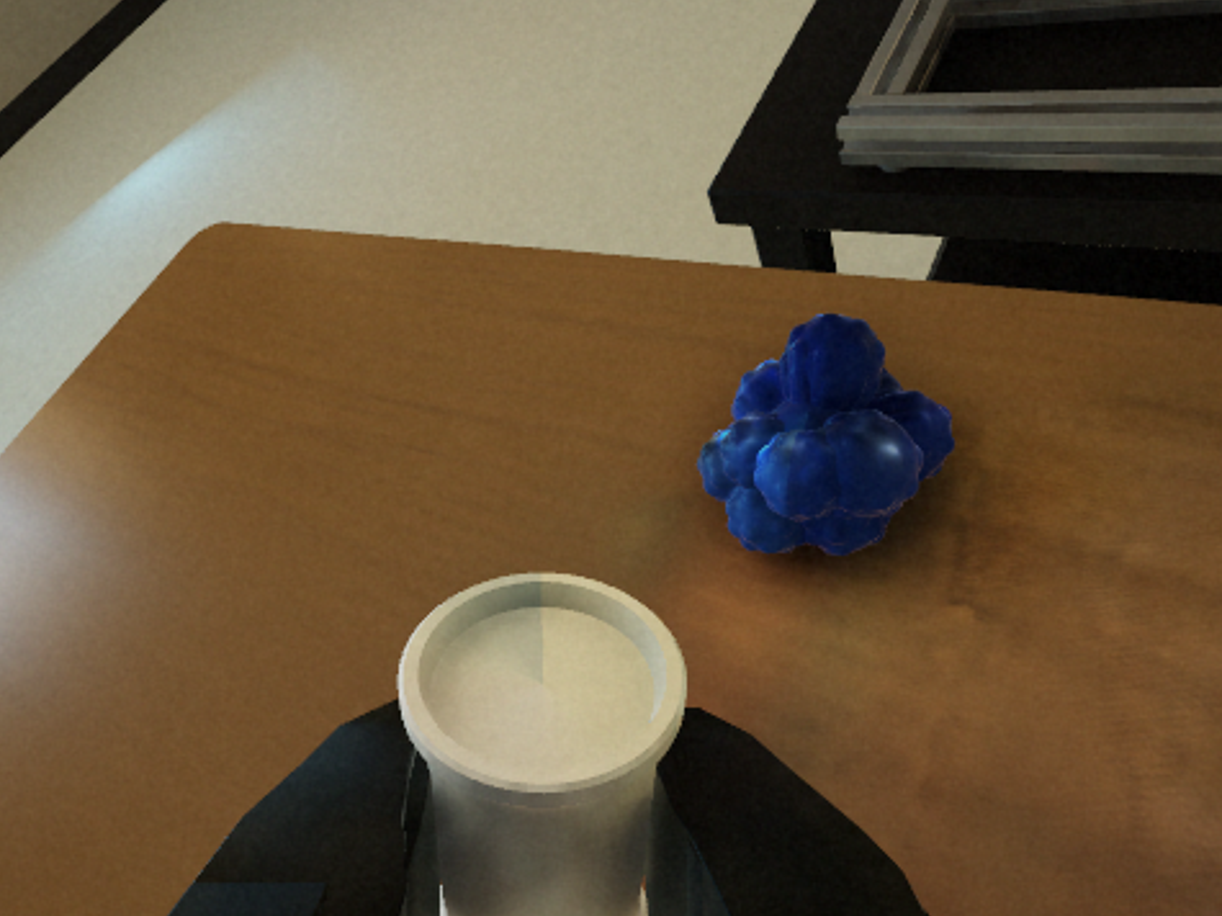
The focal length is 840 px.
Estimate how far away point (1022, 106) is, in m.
0.309
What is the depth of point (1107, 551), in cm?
15.1
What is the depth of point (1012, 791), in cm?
13.6
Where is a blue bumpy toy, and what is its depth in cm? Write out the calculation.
Location: (778, 459)
Endpoints: (730, 534), (895, 378)
Size in the image = sqrt((895 - 730)**2 + (534 - 378)**2) = 227 px
Physical size ~ 4.5 cm
Depth = focal length * physical size / size in the image = 840 * 4.5 / 227 = 16.7 cm
